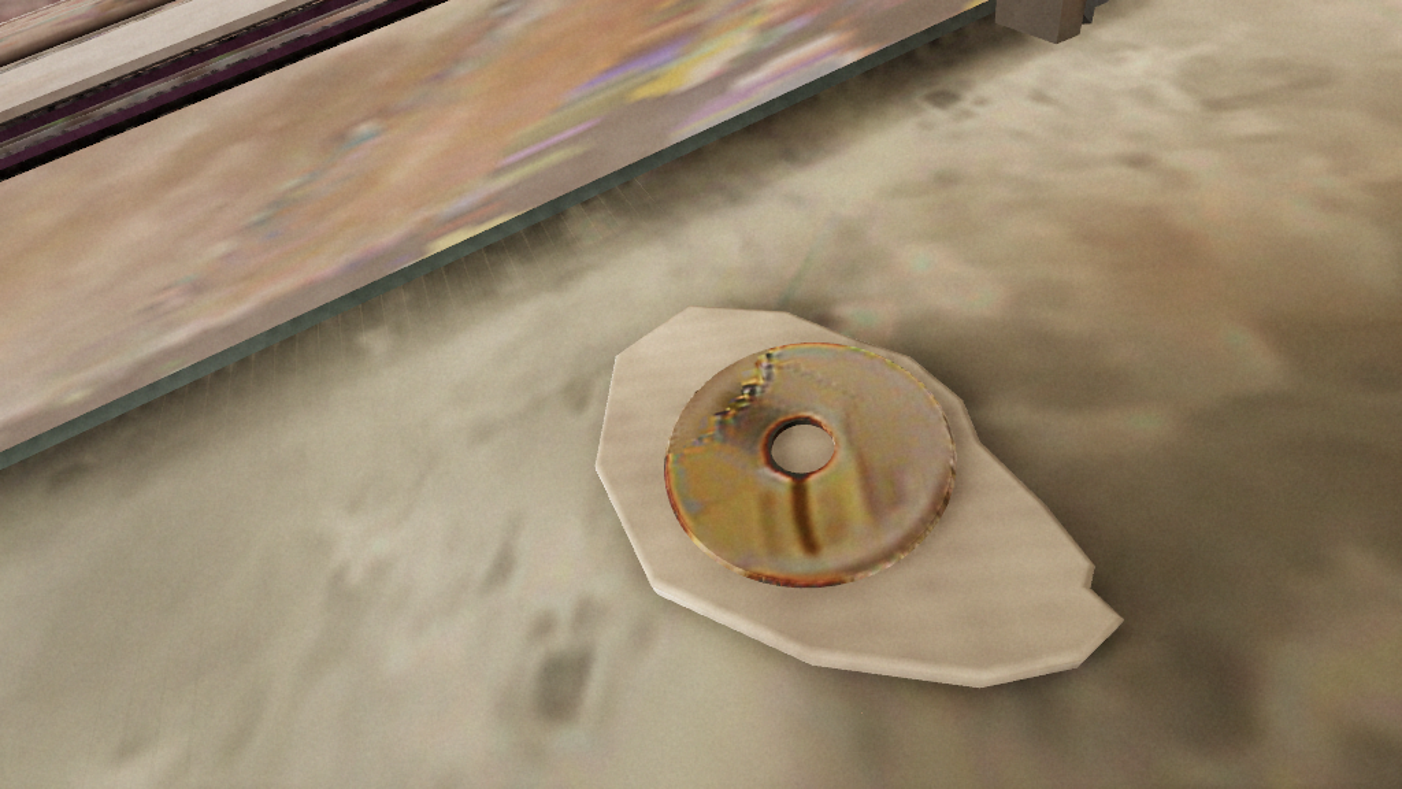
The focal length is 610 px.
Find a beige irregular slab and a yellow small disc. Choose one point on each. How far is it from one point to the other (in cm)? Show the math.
Beige irregular slab: pixel (1001, 596), depth ≈ 12.2 cm
Yellow small disc: pixel (744, 488), depth ≈ 14.8 cm
Gap across the image ≈ 5.3 cm
Depth gap = 14.8 − 12.2 = 2.6 cm
Distance = √(gap across the image² + depth gap²) = √(5.3² + 2.6²) = 5.9 cm
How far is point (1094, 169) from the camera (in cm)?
20.7
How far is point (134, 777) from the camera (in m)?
0.147
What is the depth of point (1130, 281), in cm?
17.5
